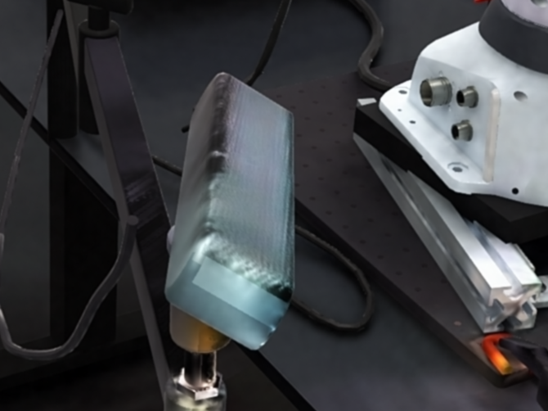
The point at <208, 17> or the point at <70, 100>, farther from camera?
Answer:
The point at <208, 17>
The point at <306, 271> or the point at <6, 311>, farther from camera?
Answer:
The point at <6, 311>
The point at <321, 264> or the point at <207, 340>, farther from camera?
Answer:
The point at <321, 264>
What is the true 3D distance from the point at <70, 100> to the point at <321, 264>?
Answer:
29 cm
